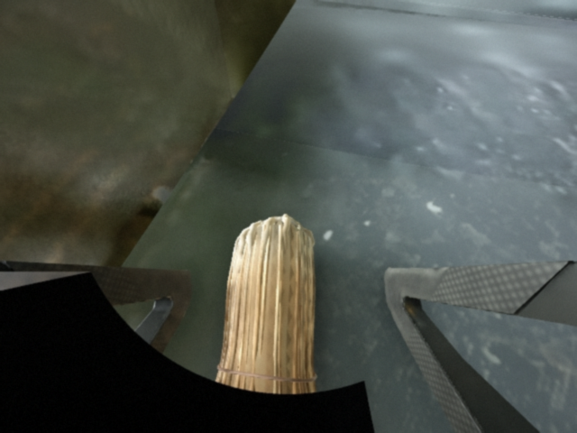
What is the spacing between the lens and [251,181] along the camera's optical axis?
0.489 feet

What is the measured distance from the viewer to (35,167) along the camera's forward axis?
0.615ft

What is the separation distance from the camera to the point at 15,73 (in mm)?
165

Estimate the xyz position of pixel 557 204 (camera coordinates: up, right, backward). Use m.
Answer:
(0.009, 0.188, -0.143)

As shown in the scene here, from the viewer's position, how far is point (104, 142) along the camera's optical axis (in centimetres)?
24.1

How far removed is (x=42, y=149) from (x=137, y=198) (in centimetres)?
11.0

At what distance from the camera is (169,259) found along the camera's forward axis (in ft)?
0.382

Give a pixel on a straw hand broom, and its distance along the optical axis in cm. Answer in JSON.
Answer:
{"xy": [276, 254], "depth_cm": 8.2}

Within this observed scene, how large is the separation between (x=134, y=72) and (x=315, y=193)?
11.61 inches

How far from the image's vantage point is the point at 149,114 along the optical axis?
29.2cm

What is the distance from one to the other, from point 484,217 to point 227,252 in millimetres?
172

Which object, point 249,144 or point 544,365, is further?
point 249,144

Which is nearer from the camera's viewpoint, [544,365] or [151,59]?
[544,365]

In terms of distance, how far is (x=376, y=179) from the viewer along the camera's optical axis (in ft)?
0.509

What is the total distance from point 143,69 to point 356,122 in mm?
289

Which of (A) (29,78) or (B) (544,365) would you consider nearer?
(B) (544,365)

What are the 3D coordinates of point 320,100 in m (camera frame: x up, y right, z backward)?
(0.116, 0.032, -0.205)

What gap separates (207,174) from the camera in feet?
0.493
